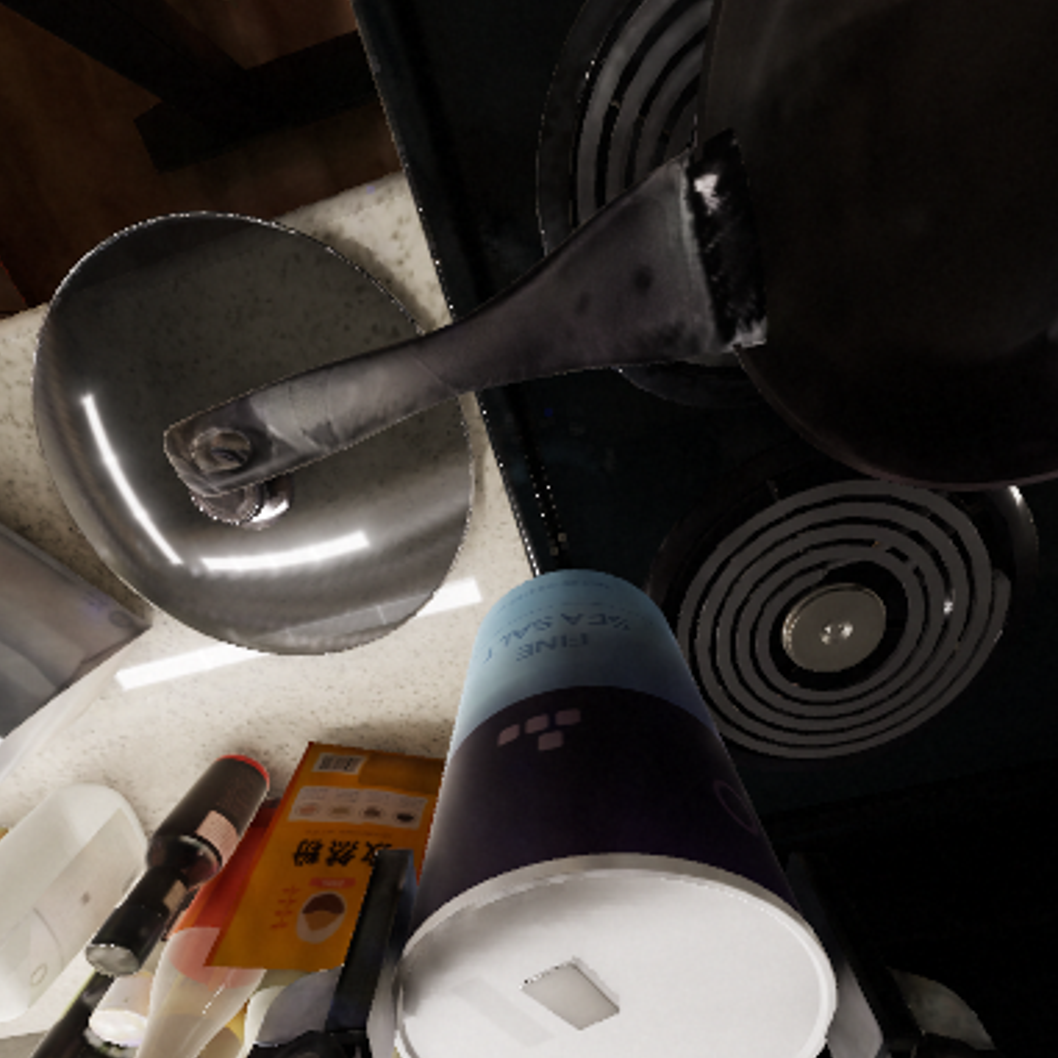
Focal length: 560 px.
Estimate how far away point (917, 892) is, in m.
0.368
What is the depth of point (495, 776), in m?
0.120
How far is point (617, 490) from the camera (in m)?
0.312
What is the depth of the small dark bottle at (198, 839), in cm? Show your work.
Real size ≈ 5.4 cm
Edge pixels: (166, 814), (227, 862)
Size in pixels = √((227 - 166)² + (862 - 814)²) = 78 px
Distance = focal length · real size / size in pixels = 560 · 5.4 / 78 = 38.8 cm
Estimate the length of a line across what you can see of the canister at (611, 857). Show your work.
Real size ≈ 7.6 cm
Edge pixels: (400, 959), (746, 793)
Size in pixels = √((746 - 400)² + (959 - 793)²) = 384 px
